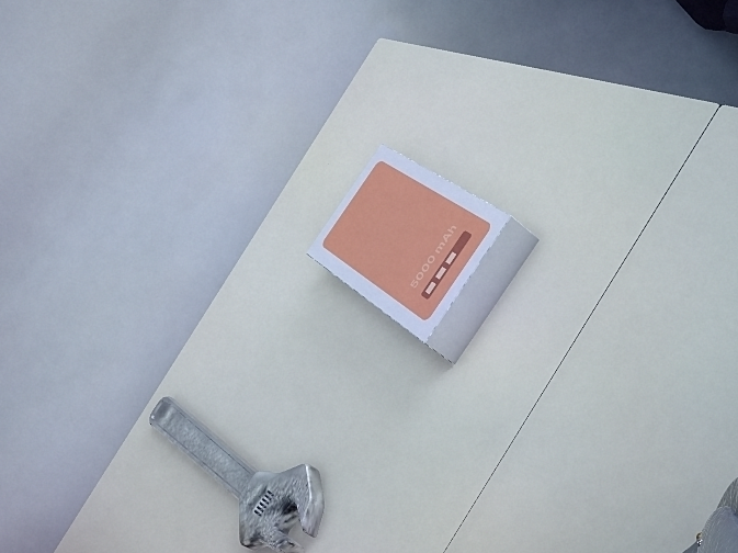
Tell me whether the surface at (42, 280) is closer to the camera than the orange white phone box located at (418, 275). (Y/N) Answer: N
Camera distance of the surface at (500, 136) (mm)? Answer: 1048 mm
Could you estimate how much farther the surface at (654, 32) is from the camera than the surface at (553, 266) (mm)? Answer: 474 mm
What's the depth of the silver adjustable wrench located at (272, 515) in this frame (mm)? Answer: 987 mm
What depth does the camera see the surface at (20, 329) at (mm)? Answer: 1134 mm
